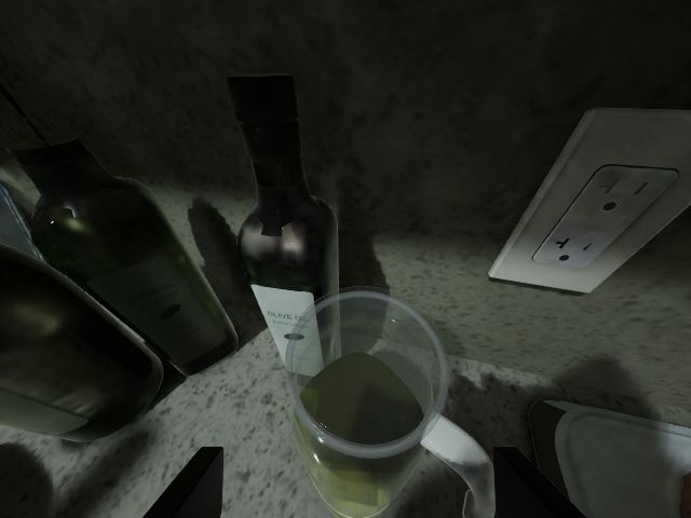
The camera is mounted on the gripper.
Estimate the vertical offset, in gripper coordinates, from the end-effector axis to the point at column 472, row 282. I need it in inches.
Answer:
The gripper's vertical error to the point at column 472, row 282, expressed in its own frame, is 2.3 in up.
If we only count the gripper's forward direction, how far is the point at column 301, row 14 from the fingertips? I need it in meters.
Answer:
That'd be 0.016 m.
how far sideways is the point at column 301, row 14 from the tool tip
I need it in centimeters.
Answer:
Best guess: 2.7 cm left.
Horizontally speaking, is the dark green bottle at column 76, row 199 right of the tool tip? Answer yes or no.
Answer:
No.
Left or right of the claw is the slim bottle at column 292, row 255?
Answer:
Hmm, left.
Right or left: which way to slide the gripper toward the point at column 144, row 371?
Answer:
Left for the point at column 144, row 371.
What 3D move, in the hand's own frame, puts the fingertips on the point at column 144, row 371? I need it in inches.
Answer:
The fingertips will meet the point at column 144, row 371 after a gripper-frame move of 8.4 in left, 1.4 in down and 6.0 in forward.
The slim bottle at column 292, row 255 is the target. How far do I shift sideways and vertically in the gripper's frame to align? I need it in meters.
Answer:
Move the gripper 0.032 m left and 0.076 m up.
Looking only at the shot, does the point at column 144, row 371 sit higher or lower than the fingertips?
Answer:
The point at column 144, row 371 is higher in the shot.
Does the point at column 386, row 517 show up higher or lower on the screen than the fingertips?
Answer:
The point at column 386, row 517 is lower in the picture.
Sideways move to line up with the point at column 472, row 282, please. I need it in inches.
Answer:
4.3 in right, roughly.
